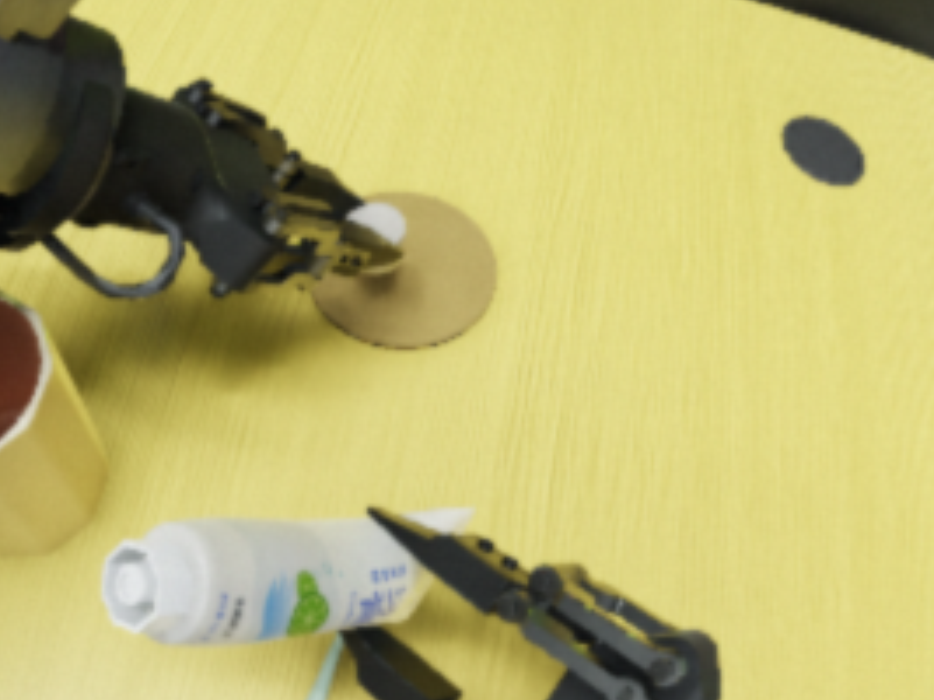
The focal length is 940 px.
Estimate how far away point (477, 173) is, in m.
0.524
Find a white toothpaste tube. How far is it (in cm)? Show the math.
Location: (267, 593)
Edges: (267, 518), (267, 639)
Span in pixels = 639 - 518 = 121 px
Actual span: about 3.4 cm
Distance from the camera = focal length * actual span / span in pixels = 940 * 3.4 / 121 = 26.4 cm
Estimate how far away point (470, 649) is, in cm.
40.4
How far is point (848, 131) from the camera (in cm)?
57.6
